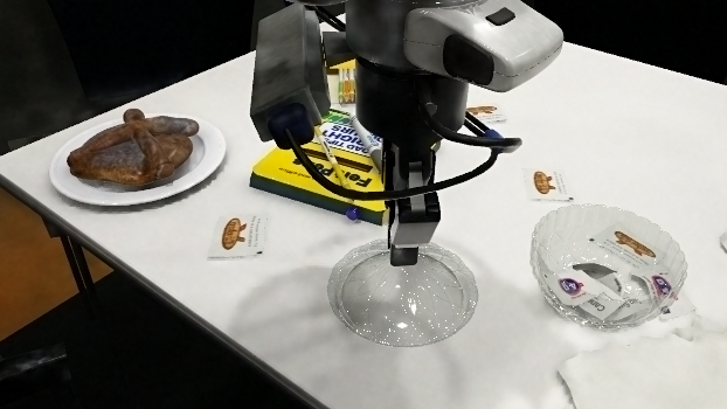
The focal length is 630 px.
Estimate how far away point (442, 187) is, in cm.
37.4
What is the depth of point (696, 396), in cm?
46.7
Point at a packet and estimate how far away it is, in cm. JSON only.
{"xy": [554, 189], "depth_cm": 68.5}
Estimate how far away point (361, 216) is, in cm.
63.5
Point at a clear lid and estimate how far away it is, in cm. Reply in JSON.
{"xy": [433, 304], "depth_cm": 49.7}
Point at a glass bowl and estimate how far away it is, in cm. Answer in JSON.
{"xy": [628, 245], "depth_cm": 57.3}
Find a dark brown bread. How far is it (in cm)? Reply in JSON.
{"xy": [147, 141], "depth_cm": 66.9}
